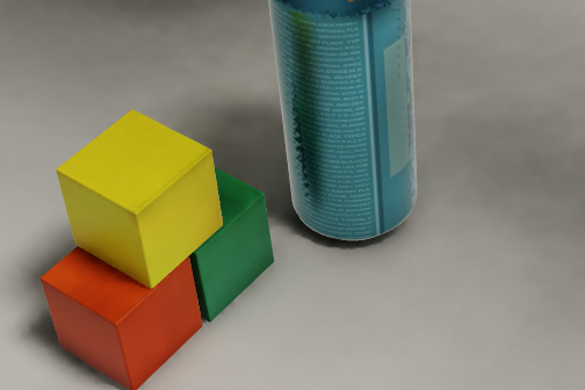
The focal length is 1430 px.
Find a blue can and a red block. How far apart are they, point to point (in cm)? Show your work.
Blue can: pixel (367, 27), depth ≈ 62.9 cm
Red block: pixel (88, 309), depth ≈ 63.7 cm
Offset across the image ≈ 17.6 cm
Depth offset = 63.7 - 62.9 = 0.8 cm
Straight-line distance = √(offset across the image² + depth offset²) = √(17.6² + 0.8²) = 17.6 cm
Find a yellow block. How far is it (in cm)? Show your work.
Pixel: (142, 225)
Opposite edges: (92, 140), (192, 252)
Span in the image = √((192 - 92)² + (252 - 140)²) = 150 px
Real span ≈ 6.8 cm
Depth = focal length × real span / span in the image = 1430 × 6.8 / 150 = 64.8 cm
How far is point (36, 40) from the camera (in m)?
0.863
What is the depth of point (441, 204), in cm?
74.5
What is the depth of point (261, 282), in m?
0.710
